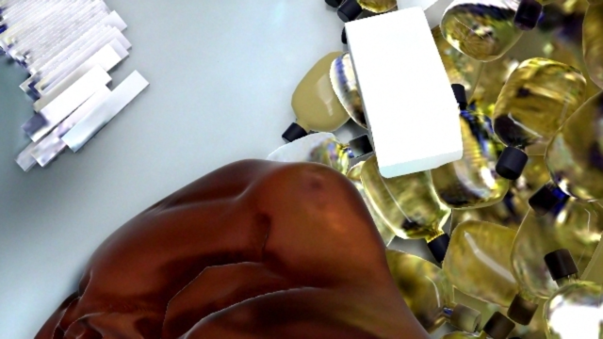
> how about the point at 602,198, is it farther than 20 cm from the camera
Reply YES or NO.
YES.
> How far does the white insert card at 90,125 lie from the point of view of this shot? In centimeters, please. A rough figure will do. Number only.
51
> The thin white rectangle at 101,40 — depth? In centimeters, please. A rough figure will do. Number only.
54
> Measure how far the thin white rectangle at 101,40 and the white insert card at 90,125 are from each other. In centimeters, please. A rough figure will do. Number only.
8
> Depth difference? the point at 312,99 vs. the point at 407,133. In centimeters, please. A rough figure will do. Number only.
9
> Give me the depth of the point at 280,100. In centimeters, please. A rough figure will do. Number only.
49
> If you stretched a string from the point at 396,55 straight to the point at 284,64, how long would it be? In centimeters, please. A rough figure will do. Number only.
13
